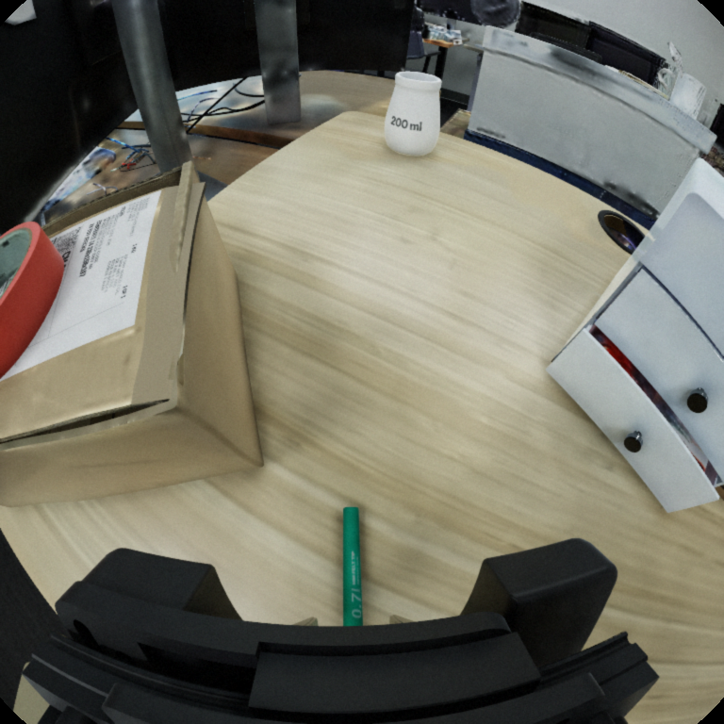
Say the depth of the white container at pixel (414, 124). Answer: Around 32.1 centimeters.
Compare the point at (56, 229) with the white box at pixel (683, 273): which one is closer to the camera? Answer: The white box at pixel (683, 273).
Could you tell me how far apart the small brown cardboard box at pixel (144, 358) and the white box at pixel (683, 273) really are? Answer: Around 23.8 centimeters.
depth from camera for the small brown cardboard box at pixel (144, 358) Answer: Around 9.7 centimeters.
please estimate depth for the point at (172, 295) Answer: Around 11.1 centimeters.
Looking at this photo, what's the depth of the point at (686, 386)? Answer: Around 13.6 centimeters.
How far do you reckon the point at (172, 295) is from the white container at pixel (414, 124)? Answer: Around 35.0 centimeters.
